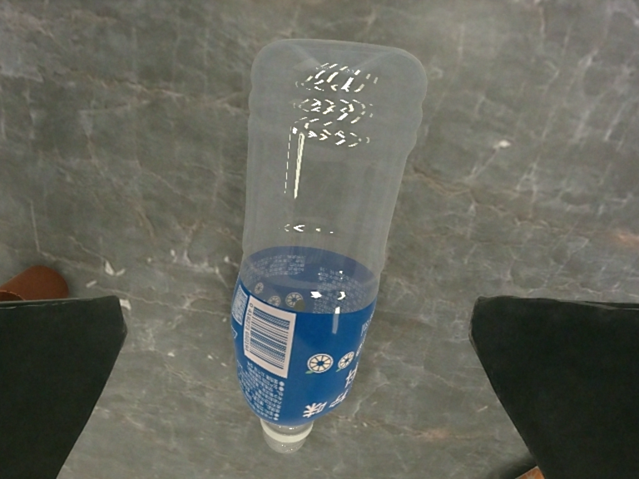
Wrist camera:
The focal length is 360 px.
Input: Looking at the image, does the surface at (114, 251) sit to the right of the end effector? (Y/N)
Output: N
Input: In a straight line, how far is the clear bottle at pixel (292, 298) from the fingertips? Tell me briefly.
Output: Approximately 5.8 cm.
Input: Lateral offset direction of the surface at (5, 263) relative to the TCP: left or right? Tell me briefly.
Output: Left, as far as I can tell.
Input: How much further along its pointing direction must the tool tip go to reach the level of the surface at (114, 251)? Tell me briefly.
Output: Estimated 10.6 cm.
